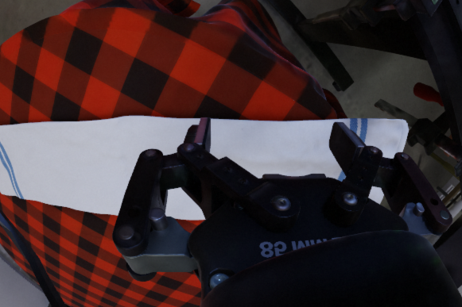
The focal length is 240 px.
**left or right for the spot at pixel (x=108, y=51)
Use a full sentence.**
To bring the tool in line with the spot at pixel (x=108, y=51), nudge it left.

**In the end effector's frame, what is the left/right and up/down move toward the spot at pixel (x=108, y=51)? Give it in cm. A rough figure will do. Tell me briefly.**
Shift 16 centimeters to the left and 5 centimeters up.

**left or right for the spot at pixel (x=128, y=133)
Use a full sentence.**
To bring the tool in line with the spot at pixel (x=128, y=133), nudge it left.

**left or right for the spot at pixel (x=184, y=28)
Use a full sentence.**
To bring the tool in line with the spot at pixel (x=184, y=28), nudge it left.

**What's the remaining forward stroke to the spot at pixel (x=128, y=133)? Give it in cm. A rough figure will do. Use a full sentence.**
The remaining forward travel before the fingers are even with the spot at pixel (x=128, y=133) is 5 centimeters.

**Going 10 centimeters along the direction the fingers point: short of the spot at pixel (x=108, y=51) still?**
no

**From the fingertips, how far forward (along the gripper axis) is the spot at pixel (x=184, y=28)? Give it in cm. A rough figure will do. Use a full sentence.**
The gripper's remaining advance to be level with the spot at pixel (x=184, y=28) is 7 centimeters.

